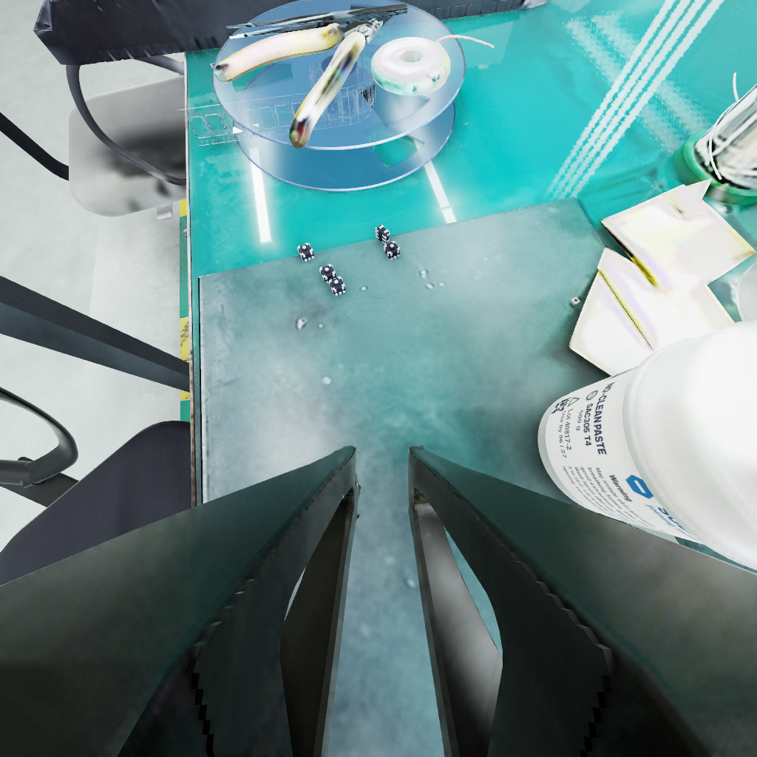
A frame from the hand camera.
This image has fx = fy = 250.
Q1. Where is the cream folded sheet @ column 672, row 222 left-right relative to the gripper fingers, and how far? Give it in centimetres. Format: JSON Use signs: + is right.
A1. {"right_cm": 19.0}

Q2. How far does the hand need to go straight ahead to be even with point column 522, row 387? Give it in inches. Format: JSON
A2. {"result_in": 2.2}

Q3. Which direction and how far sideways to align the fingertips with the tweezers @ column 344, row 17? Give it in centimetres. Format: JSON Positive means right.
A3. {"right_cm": -2.6}

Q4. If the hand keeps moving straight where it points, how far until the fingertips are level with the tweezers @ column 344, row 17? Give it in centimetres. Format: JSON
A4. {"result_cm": 16.9}

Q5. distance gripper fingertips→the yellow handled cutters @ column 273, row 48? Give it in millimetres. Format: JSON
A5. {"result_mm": 271}

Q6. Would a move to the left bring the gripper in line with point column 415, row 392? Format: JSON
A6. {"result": false}

